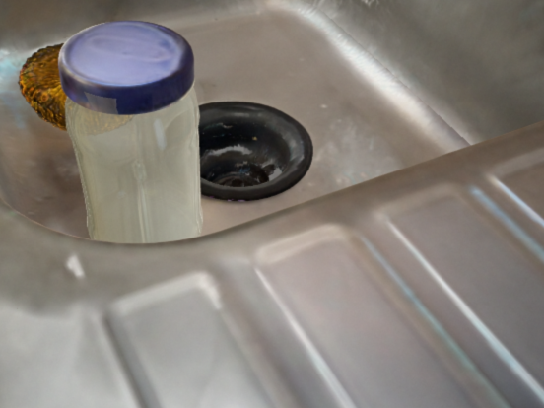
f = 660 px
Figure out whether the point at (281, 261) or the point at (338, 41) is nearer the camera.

the point at (281, 261)

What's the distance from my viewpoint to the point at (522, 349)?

about 8.6 inches

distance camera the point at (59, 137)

about 19.7 inches

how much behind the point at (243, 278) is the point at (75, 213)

about 8.6 inches

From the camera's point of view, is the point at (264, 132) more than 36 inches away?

nope

